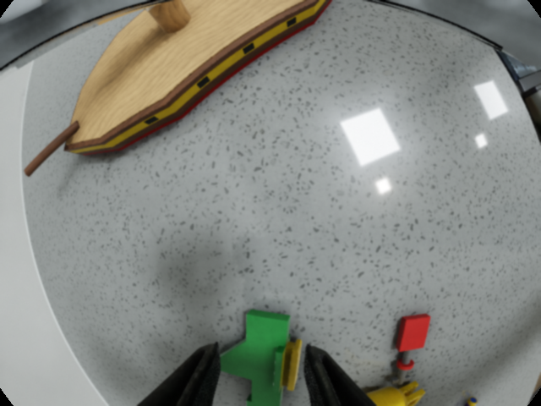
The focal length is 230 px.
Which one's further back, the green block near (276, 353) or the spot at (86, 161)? The spot at (86, 161).
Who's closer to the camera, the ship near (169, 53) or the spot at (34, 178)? The ship near (169, 53).
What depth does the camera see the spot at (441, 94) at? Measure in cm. 11.5 cm.
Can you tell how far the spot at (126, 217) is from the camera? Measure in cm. 14.0 cm.
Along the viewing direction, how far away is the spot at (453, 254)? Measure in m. 0.113 m.
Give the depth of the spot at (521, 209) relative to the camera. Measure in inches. 4.1 in.
